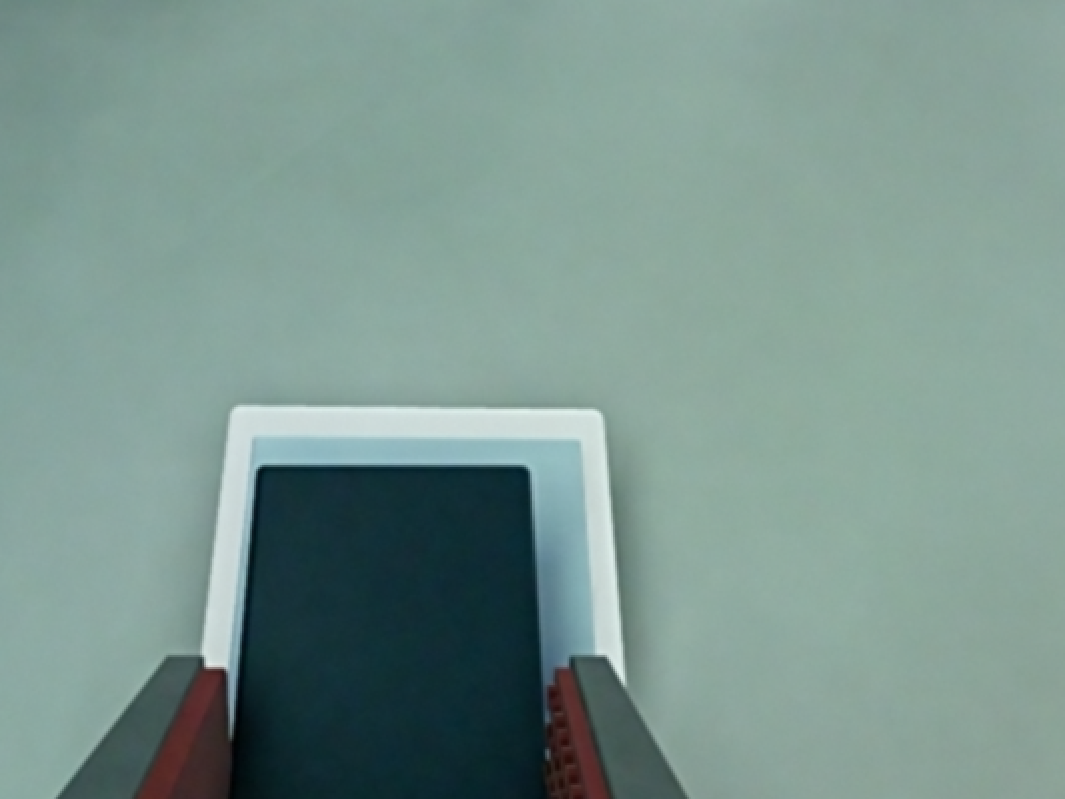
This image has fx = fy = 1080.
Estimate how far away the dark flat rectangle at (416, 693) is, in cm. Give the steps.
True span ≈ 3.9 cm
Opposite edges: (236, 693), (542, 693)
Apparent span = 542 - 236 = 306 px
Depth = focal length * true span / apparent span = 1080 * 3.9 / 306 = 13.8 cm
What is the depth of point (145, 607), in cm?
19.8
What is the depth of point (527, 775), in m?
0.14
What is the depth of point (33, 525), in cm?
20.6
